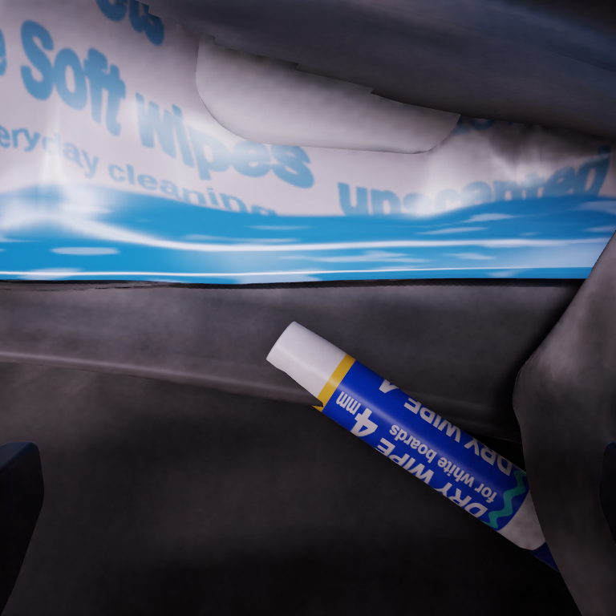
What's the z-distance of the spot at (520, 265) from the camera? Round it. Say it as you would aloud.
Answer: twenty centimetres
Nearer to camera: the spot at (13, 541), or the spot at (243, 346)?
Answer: the spot at (13, 541)
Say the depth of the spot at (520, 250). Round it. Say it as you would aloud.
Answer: twenty centimetres
